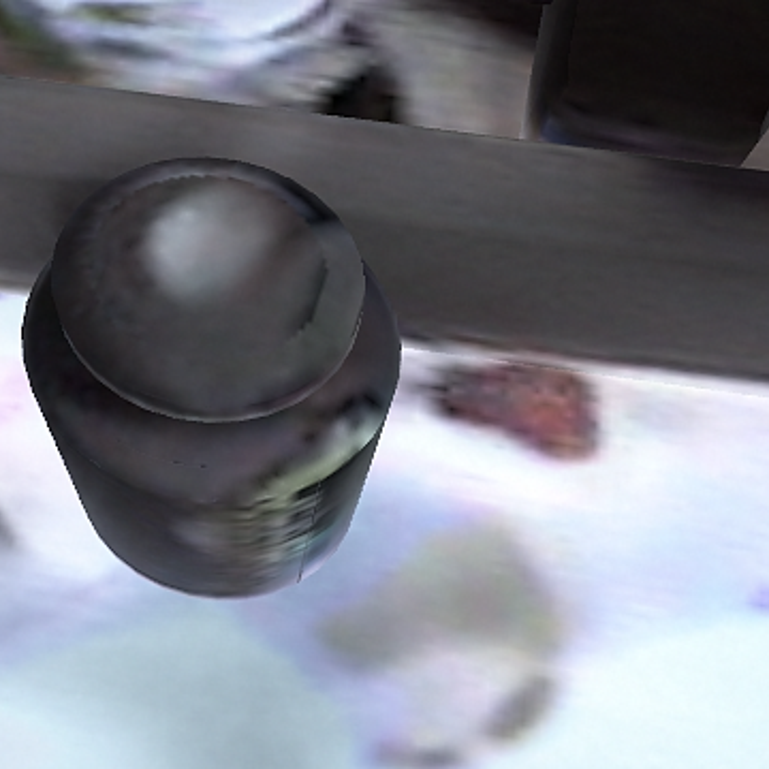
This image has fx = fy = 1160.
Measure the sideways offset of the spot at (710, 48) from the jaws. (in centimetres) right 8 cm
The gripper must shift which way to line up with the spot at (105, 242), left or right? left
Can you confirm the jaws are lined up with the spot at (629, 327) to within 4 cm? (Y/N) N
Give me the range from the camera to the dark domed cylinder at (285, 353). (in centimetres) approximately 14 cm
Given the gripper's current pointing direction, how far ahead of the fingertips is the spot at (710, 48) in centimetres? approximately 12 cm
